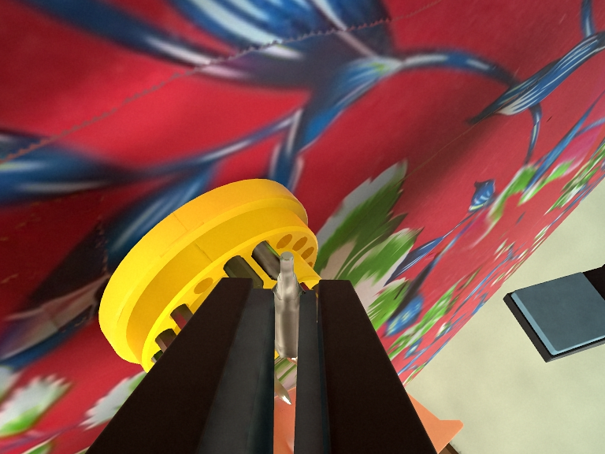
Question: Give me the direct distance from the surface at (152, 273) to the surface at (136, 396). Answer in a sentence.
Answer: The Euclidean distance from the surface at (152, 273) to the surface at (136, 396) measures 6.8 centimetres.

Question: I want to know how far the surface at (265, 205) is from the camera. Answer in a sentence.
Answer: The surface at (265, 205) sits 11.6 centimetres from the camera.

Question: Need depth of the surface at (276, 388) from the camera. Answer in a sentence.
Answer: The depth of the surface at (276, 388) is 13.0 centimetres.

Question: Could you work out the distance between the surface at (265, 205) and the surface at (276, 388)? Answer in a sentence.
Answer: A straight line from the surface at (265, 205) to the surface at (276, 388) would be 4.7 centimetres long.

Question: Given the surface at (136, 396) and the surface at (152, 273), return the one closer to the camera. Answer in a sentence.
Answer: Out of the surface at (136, 396) and the surface at (152, 273), closest to the camera is the surface at (136, 396).

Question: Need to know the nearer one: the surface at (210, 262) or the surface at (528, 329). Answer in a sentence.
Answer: The surface at (210, 262) and the surface at (528, 329) differ in depth, and the closer of them is the surface at (210, 262).

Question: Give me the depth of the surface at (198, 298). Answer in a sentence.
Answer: Looking through the camera, the surface at (198, 298) is about 10.8 centimetres away.

